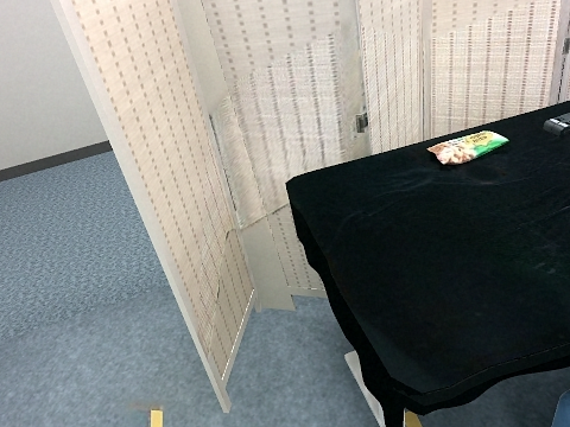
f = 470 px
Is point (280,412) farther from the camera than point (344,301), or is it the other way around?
point (280,412)

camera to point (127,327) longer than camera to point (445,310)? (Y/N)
Y

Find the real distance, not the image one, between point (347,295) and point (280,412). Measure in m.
0.774

